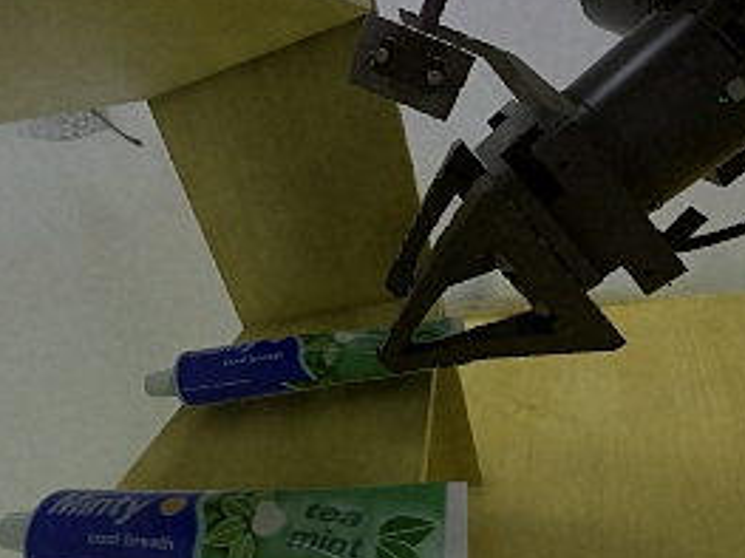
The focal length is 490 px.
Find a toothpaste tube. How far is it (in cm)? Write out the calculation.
Location: (253, 363)
Edges: (279, 337), (288, 393)
Apparent size = sqrt((288 - 279)^2 + (393 - 337)^2) = 57 px
True size ≈ 2.9 cm
Distance = focal length * true size / apparent size = 490 * 2.9 / 57 = 24.9 cm
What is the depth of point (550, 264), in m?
0.146
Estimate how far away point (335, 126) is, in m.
0.284
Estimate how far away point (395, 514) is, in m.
0.152
